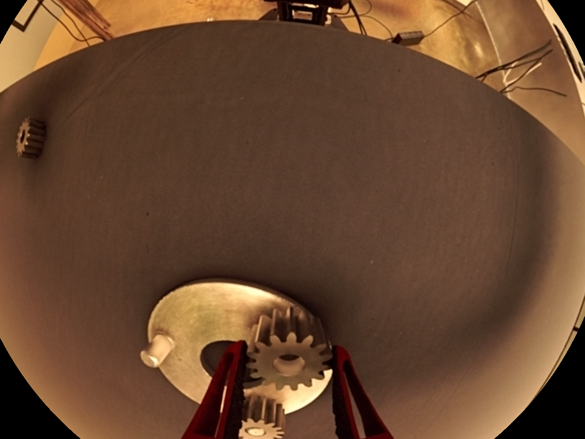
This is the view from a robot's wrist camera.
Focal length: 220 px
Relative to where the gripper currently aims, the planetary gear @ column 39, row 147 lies 26.5 centimetres left and 12.0 centimetres up.
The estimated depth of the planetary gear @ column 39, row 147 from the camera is 12.5 centimetres.
